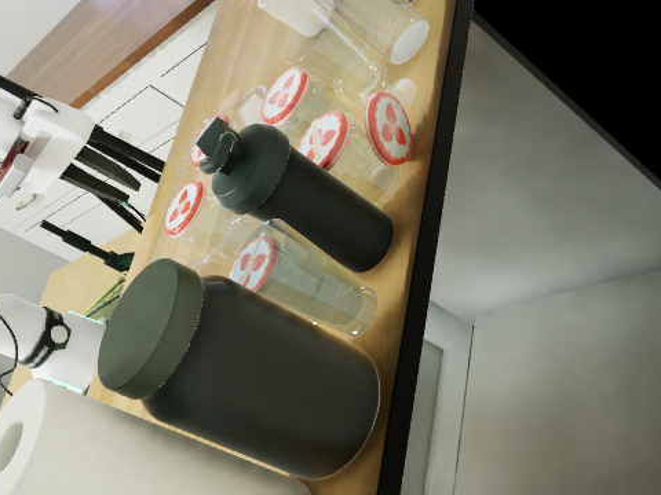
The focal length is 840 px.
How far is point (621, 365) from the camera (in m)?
1.478
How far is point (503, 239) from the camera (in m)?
1.522
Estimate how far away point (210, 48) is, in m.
1.602
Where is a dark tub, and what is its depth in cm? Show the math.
Location: (251, 362)
Opposite edges: (237, 452), (303, 317)
Span in pixels = sqrt((303 - 237)^2 + (452 - 317)^2) = 150 px
Real span ≈ 13.1 cm
Distance from the camera = focal length * real span / span in pixels = 840 * 13.1 / 150 = 73.4 cm
